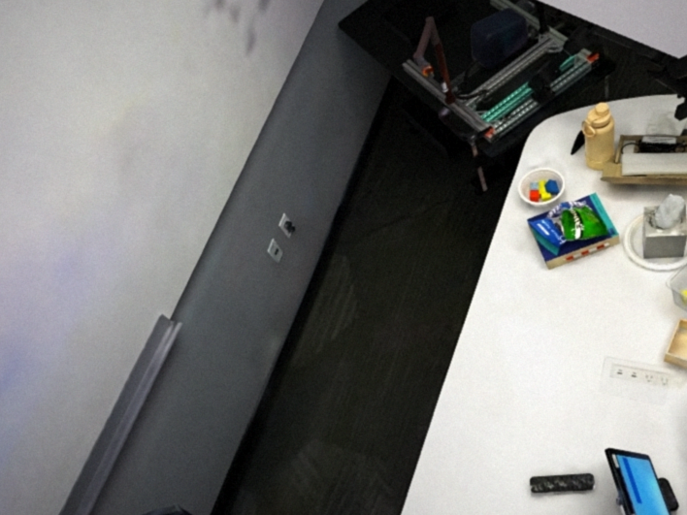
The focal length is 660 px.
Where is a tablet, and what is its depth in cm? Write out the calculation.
Position in the image: (636, 500)
Opposite edges: (621, 511), (672, 489)
Apparent size = √((672 - 621)² + (511 - 489)²) = 56 px
Actual size ≈ 14.3 cm
Depth = focal length · actual size / apparent size = 660 · 14.3 / 56 = 168.5 cm
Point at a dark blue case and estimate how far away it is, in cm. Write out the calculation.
Position in the image: (512, 25)
Opposite edges: (485, 17), (510, 55)
Apparent size = √((510 - 485)² + (55 - 17)²) = 45 px
Actual size ≈ 17.8 cm
Depth = focal length · actual size / apparent size = 660 · 17.8 / 45 = 261.1 cm
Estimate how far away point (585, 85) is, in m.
2.466
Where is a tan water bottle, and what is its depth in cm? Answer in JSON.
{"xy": [596, 150], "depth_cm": 220.0}
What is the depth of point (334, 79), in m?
3.288
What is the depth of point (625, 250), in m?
2.116
